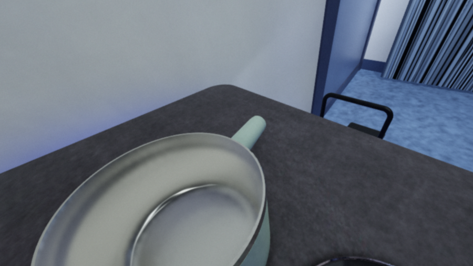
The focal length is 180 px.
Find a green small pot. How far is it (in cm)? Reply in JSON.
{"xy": [198, 238], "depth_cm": 19.2}
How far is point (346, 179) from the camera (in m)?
0.24
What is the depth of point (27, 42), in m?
0.27
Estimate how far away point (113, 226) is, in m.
0.17
